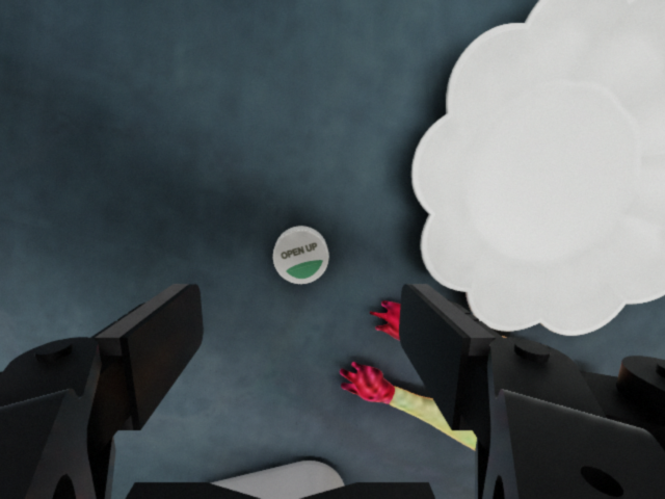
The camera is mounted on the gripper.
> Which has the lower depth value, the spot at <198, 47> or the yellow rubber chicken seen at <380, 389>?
the spot at <198, 47>
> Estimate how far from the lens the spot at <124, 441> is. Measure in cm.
18.5 cm
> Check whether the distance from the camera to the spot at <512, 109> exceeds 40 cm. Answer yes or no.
no
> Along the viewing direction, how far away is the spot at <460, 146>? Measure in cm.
15.7 cm
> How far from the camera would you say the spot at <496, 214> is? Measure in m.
0.173 m
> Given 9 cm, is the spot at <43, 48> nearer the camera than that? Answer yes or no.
no
